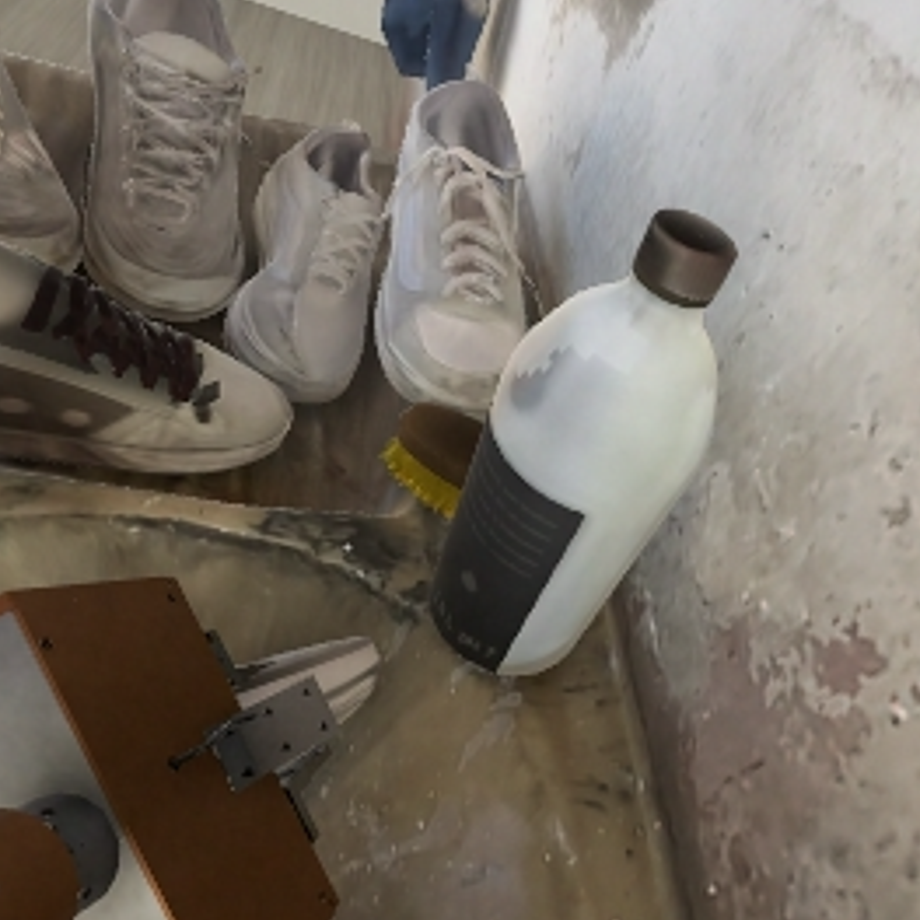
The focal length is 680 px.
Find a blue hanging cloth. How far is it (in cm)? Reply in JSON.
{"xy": [463, 19], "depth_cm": 85.0}
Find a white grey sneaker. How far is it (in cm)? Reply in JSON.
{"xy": [456, 302], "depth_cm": 47.4}
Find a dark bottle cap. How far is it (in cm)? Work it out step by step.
Position in the image: (687, 260)
Endpoints: (644, 232), (727, 274)
Size in pixels = √((727 - 644)² + (274 - 232)²) = 93 px
Physical size ≈ 3.1 cm
Depth = focal length · physical size / size in pixels = 680 · 3.1 / 93 = 22.7 cm
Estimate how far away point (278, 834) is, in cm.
26.6
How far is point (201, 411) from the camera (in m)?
0.431
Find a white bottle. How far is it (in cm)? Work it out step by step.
Position in the image: (547, 519)
Endpoints: (486, 423), (664, 520)
Size in pixels = √((664 - 486)² + (520 - 423)²) = 203 px
Physical size ≈ 8.6 cm
Depth = focal length · physical size / size in pixels = 680 · 8.6 / 203 = 28.8 cm
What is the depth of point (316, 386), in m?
0.520
